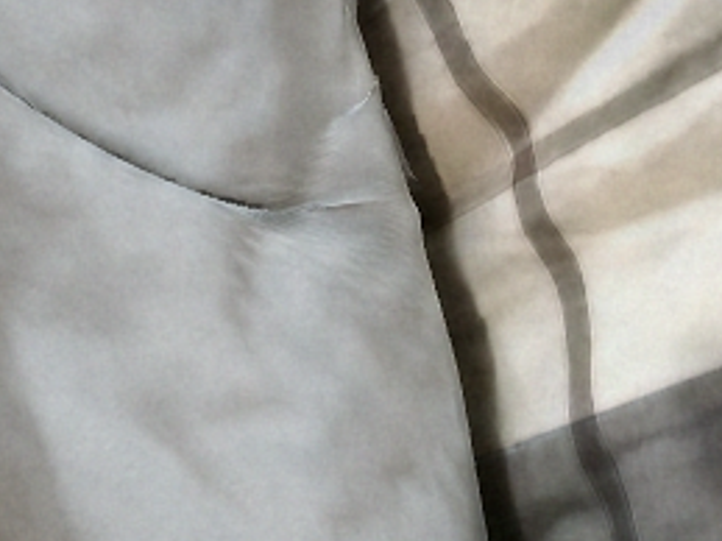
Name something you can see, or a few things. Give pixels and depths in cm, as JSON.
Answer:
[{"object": "light grey pillow", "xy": [171, 414], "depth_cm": 34.6}]

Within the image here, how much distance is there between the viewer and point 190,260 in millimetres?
342

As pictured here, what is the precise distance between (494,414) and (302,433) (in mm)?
65

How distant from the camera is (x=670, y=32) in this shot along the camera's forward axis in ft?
1.032

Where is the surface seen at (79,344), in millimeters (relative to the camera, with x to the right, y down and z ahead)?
(-84, 22, 361)

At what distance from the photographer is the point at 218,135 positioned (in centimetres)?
34.4

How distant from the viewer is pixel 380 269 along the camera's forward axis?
346 millimetres

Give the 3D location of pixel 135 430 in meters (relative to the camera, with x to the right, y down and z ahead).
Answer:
(-0.066, 0.047, 0.353)

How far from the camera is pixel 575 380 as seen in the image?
0.345m

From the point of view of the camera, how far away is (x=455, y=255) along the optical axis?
37.8cm

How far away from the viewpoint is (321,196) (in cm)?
34.9

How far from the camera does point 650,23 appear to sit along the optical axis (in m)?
0.318
